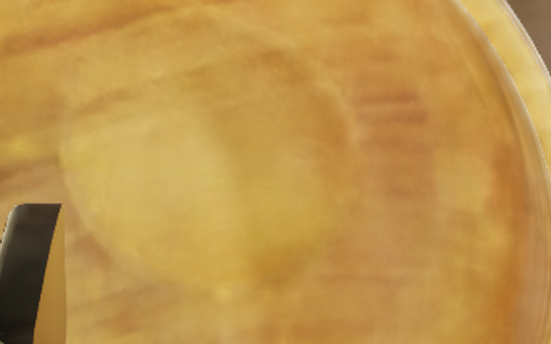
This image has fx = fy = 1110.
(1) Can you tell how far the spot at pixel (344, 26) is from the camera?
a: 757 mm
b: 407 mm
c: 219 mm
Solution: b
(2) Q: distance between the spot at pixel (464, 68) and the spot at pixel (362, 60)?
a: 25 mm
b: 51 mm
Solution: b
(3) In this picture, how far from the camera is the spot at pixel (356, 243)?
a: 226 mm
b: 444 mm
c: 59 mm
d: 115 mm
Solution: b
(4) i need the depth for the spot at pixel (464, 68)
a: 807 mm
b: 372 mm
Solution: b
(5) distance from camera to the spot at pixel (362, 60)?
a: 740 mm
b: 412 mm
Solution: b
